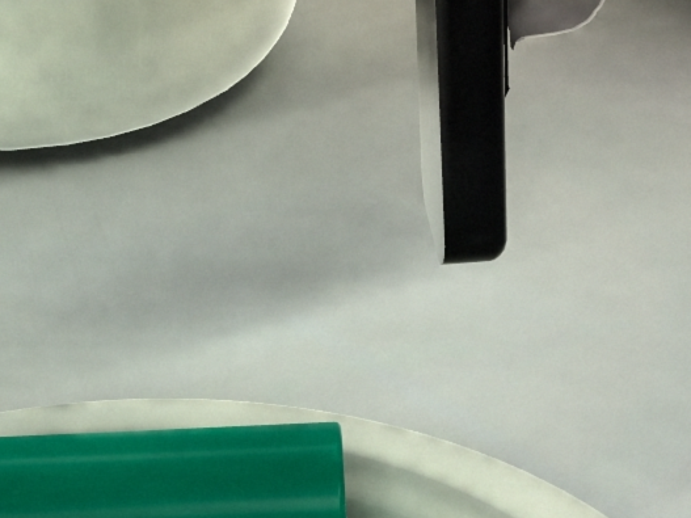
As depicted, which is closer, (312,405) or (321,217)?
(312,405)

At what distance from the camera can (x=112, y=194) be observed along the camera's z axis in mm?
407

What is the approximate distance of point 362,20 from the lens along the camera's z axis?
48.1 cm

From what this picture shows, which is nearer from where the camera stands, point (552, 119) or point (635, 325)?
point (635, 325)

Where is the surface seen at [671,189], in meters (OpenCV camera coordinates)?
(0.060, -0.013, 0.401)

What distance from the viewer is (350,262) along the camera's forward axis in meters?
0.380

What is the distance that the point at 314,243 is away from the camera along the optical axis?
38.7cm

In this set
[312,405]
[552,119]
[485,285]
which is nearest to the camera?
[312,405]

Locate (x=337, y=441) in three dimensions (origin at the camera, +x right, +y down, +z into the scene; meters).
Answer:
(-0.001, 0.023, 0.273)

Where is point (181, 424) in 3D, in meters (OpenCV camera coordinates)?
(-0.023, 0.023, 0.303)

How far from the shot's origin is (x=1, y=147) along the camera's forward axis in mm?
417

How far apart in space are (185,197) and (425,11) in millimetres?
167

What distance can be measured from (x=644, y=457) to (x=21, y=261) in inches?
4.83

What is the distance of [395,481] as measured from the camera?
29.2 centimetres

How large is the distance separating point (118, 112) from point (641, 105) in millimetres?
105

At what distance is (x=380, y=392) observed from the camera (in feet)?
1.120

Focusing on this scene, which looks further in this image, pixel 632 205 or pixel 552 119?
pixel 552 119

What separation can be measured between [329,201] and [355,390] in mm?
67

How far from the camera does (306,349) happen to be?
0.354 m

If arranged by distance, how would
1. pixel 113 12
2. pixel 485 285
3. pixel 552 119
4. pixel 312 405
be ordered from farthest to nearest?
pixel 552 119 > pixel 113 12 > pixel 485 285 > pixel 312 405

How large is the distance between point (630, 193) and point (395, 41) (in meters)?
0.088

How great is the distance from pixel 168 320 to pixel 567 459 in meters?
0.077

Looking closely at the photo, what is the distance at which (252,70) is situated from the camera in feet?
1.502
